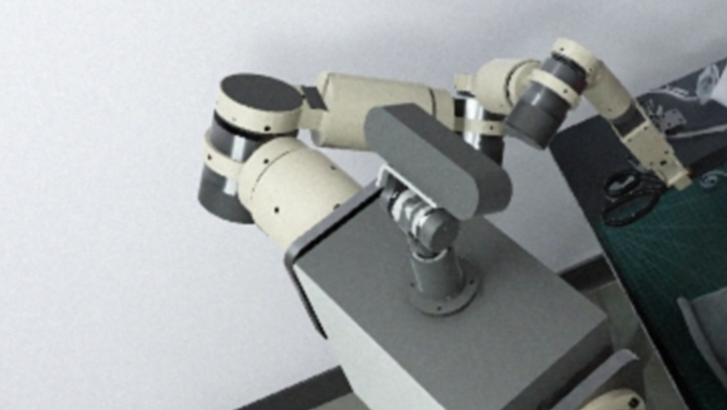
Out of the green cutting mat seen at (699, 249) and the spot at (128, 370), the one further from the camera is the spot at (128, 370).
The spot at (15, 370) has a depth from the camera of 7.3 ft.
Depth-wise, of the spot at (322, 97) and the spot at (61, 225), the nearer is the spot at (322, 97).
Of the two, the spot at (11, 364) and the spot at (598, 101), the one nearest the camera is the spot at (598, 101).
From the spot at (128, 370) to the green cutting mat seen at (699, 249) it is 4.0 ft.
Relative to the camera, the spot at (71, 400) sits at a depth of 7.7 ft.
